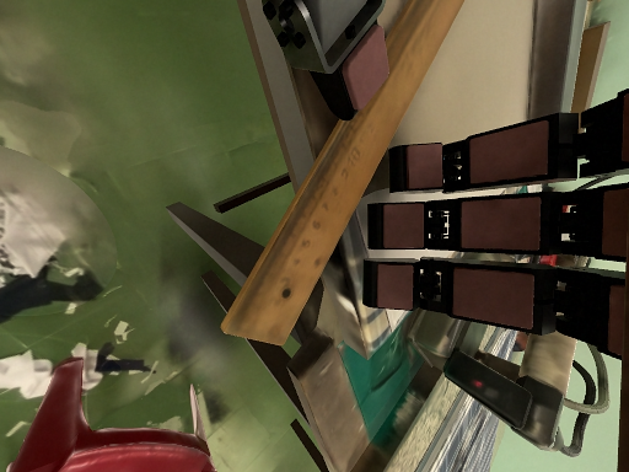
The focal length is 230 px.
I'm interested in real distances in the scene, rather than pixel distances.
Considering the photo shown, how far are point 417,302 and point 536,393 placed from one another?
202mm

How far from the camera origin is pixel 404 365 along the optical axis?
0.294 metres

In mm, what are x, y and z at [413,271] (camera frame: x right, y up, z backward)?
(52, -18, -123)

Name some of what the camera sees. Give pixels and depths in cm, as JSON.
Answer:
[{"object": "iron water hose", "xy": [605, 396], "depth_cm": 26.2}, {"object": "long wooden ruler", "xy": [307, 225], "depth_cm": 10.9}, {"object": "iron cable", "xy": [575, 444], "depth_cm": 25.3}, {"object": "blue checked cloth", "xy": [461, 430], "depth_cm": 45.4}, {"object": "steam iron", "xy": [543, 361], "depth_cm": 22.5}]

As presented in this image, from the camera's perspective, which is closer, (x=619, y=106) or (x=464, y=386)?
(x=619, y=106)

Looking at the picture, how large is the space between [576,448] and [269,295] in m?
0.388

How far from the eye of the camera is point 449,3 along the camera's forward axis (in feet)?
0.466

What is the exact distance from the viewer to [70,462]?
1.648 ft

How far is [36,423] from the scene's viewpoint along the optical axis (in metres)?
0.551

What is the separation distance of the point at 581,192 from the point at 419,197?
8.9 cm

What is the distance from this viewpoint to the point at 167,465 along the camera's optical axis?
645 mm

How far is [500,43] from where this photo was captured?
215 mm

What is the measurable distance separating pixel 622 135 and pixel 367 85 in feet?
0.307

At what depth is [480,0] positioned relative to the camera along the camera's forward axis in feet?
0.582

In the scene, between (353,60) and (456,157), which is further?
(456,157)

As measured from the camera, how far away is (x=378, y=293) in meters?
0.124

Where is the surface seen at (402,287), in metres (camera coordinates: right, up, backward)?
(0.046, -0.027, -0.122)

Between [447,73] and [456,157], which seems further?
[447,73]
